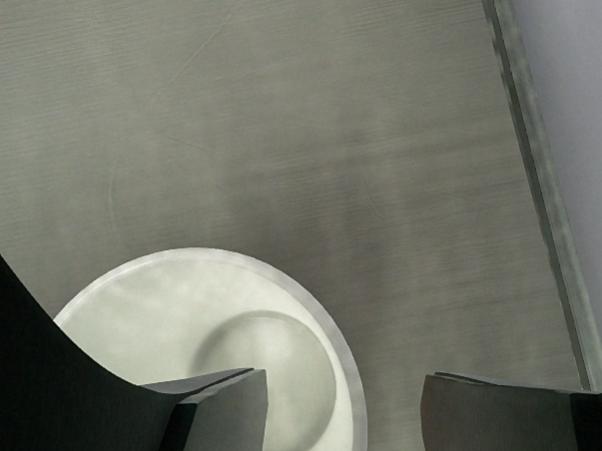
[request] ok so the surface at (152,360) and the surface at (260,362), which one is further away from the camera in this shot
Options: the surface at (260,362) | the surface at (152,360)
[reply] the surface at (260,362)
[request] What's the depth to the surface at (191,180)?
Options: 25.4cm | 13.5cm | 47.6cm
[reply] 25.4cm
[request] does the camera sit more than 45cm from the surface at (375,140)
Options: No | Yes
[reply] No
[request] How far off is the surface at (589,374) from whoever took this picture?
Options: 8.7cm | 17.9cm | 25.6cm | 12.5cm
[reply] 25.6cm
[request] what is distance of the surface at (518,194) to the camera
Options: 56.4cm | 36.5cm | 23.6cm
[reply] 23.6cm
